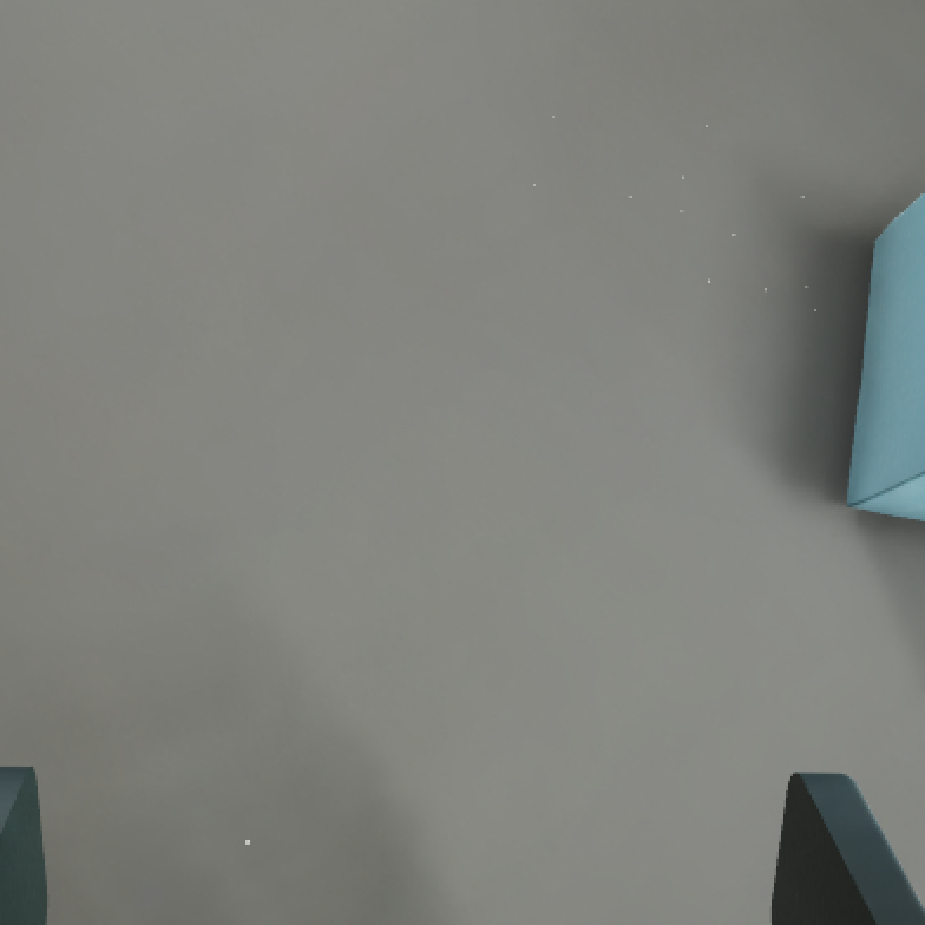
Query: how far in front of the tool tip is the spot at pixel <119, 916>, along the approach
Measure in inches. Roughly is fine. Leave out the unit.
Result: 3
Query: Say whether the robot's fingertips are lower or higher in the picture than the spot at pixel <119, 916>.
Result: higher
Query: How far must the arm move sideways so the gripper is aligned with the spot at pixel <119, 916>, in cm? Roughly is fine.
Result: 5 to the left
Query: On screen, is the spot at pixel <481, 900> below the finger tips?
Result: yes
